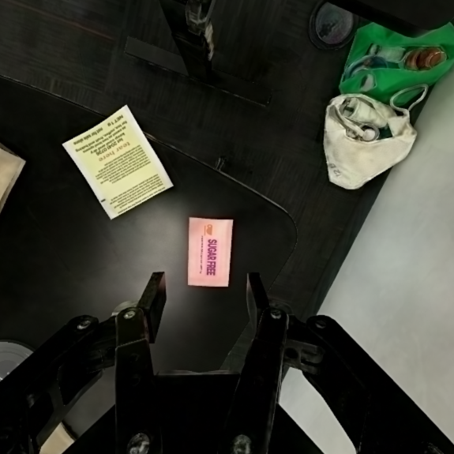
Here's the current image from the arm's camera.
Input: Is the yellow packet located at (126, 161) within 50 millimeters of the gripper's line of approach?
Output: no
Input: closer to the fingers: point (87, 193) or the pink packet located at (205, 235)
Output: the pink packet located at (205, 235)
Input: Determine the vertical component, in the gripper camera image, of point (165, 224)'s offset from the gripper's pointing line.
Output: up 23 millimeters
